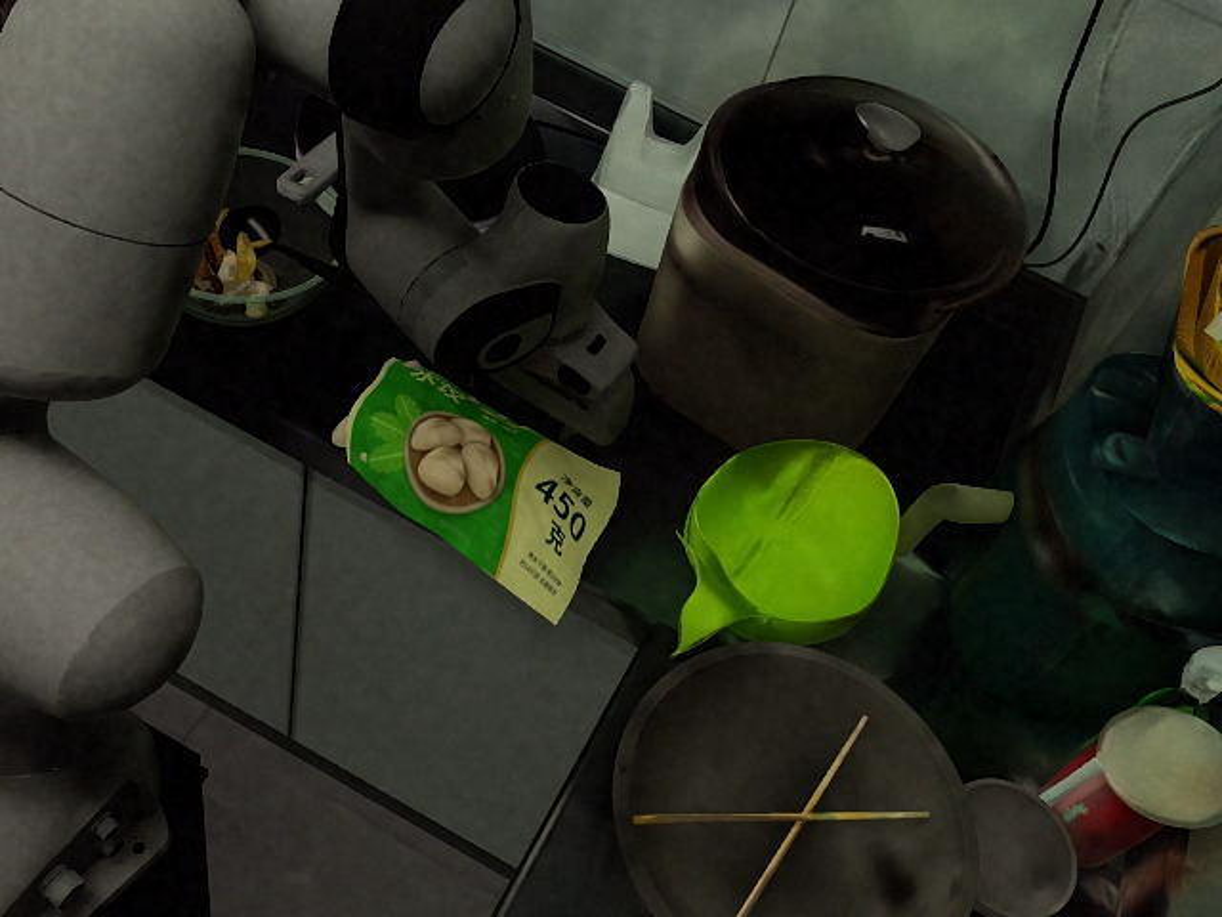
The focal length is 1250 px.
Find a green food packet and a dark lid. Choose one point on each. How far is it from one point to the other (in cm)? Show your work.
Green food packet: pixel (512, 505), depth ≈ 109.4 cm
Dark lid: pixel (869, 191), depth ≈ 108.2 cm
Difference in the image plane ≈ 41.0 cm
Depth difference = 109.4 - 108.2 = 1.2 cm
Distance = sqrt(difference in the image plane^2 + depth difference^2) = sqrt(41.0^2 + 1.2^2) = 41.0 cm
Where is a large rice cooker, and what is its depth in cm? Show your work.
Location: (747, 339)
Edge pixels: (674, 211), (908, 376)
Span in pixels = sqrt((908 - 674)^2 + (376 - 211)^2) = 286 px
Actual span ≈ 25.3 cm
Depth = focal length * actual span / span in pixels = 1250 * 25.3 / 286 = 110.6 cm
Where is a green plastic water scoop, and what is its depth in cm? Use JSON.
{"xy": [829, 537], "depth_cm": 117.5}
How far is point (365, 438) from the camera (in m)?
1.11
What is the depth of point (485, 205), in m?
1.28
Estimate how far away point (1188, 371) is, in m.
0.86
